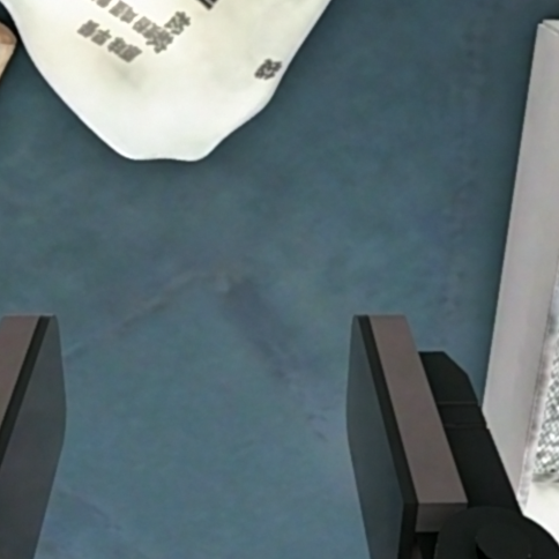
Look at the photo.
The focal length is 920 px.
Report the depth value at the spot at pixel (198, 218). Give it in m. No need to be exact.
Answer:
The spot at pixel (198, 218) sits about 0.32 metres away.
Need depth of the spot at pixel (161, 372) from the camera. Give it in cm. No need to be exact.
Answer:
Somewhere near 36 centimetres.
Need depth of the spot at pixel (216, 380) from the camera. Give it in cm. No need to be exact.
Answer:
I'd estimate 36 centimetres.
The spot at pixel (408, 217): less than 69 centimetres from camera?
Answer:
Yep.
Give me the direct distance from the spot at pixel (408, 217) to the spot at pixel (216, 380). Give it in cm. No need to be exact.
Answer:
Close to 10 centimetres.
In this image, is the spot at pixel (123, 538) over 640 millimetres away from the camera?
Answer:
Nope.
